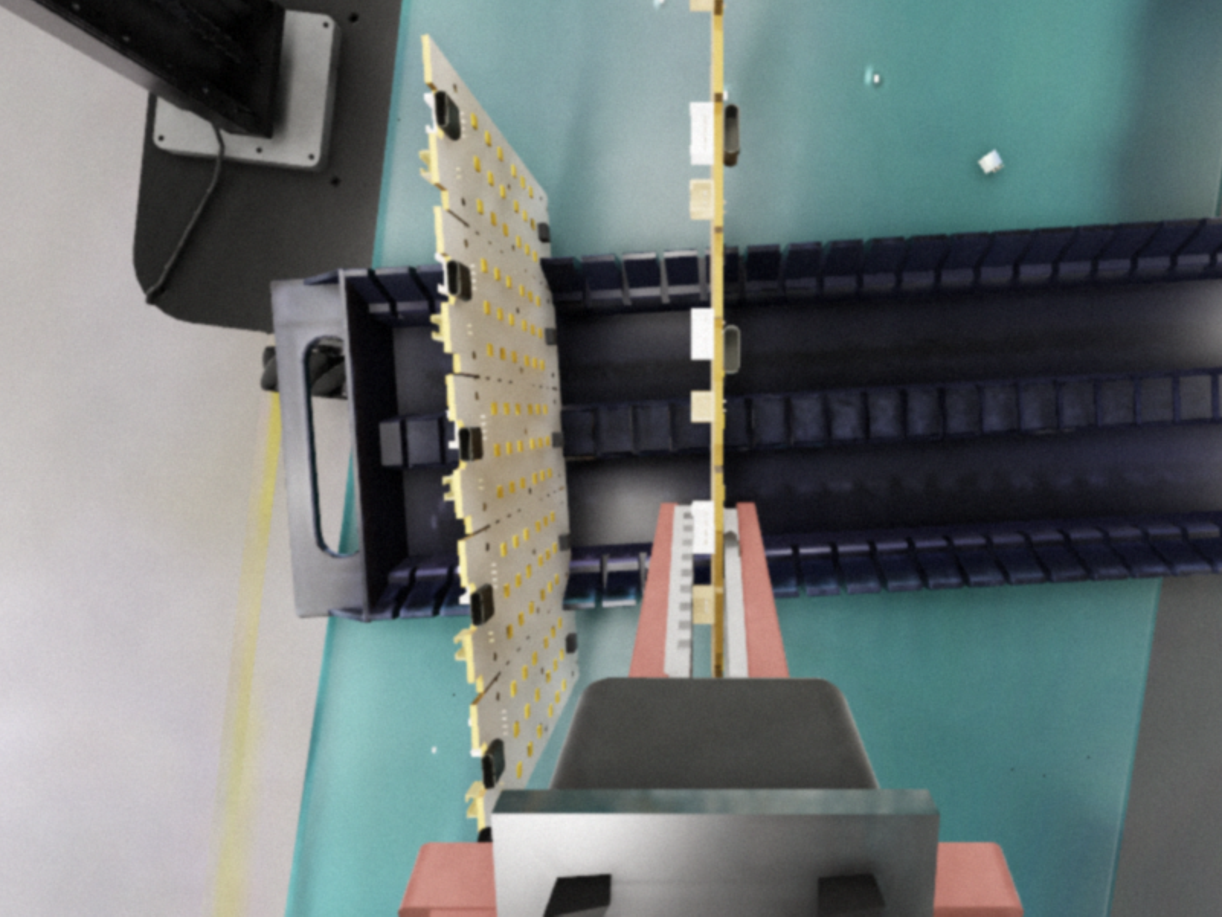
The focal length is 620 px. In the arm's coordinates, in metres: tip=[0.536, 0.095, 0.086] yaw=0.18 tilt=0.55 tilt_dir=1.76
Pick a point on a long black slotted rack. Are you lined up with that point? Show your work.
Long black slotted rack: at (1077, 446)
Where the gripper would land: (708, 476)
Offset right in the image ≈ 0.161 m
Offset up in the image ≈ 0.013 m
Image right, in the arm's axes = (cos(yaw), sin(yaw)) = (cos(0.18), sin(0.18)) = (0.984, 0.179)
Image up, in the arm's axes = (-sin(yaw), cos(yaw)) = (-0.179, 0.984)
Move = offset right · image right + offset up · image up = 0.161 · (0.984, 0.179) + 0.013 · (-0.179, 0.984) = (0.156, 0.042) m
Goal = tip + move = (0.536, 0.095) + (0.156, 0.042) = (0.692, 0.137) m
Distance to move = √(0.156² + 0.042²) = 0.162 m
Lined up (within 0.02 m)? 0.162 ≥ 0.02, so no
